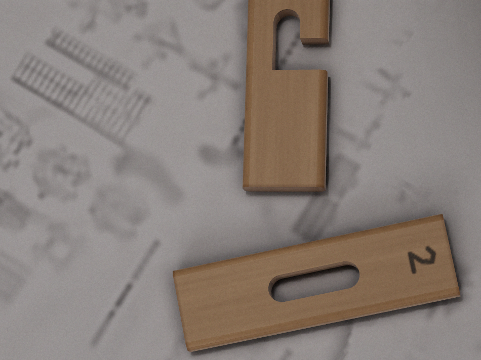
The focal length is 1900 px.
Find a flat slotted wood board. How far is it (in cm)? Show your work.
Location: (401, 276)
Edge pixels: (179, 312), (451, 255)
Apparent size = sqrt((451 - 179)**2 + (312 - 255)**2) = 278 px
True size ~ 9.2 cm
Distance = focal length * true size / apparent size = 1900 * 9.2 / 278 = 62.9 cm
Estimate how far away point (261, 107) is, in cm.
64.5
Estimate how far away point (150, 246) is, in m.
0.652
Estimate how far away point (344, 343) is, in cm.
63.4
